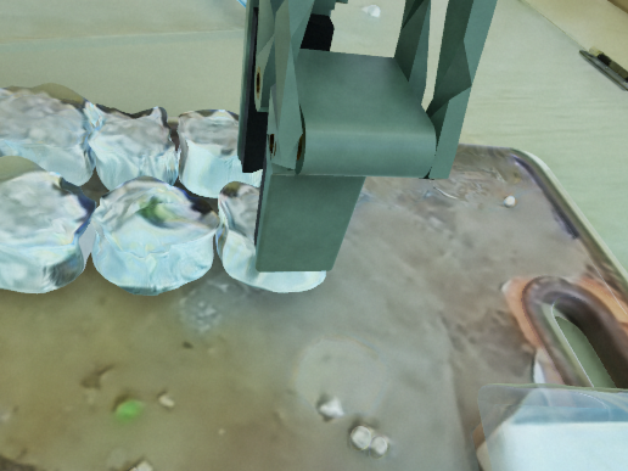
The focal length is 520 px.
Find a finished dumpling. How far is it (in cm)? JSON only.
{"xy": [141, 145], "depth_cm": 18.3}
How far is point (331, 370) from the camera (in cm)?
16.1
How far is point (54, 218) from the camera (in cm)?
15.0
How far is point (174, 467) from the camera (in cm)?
13.1
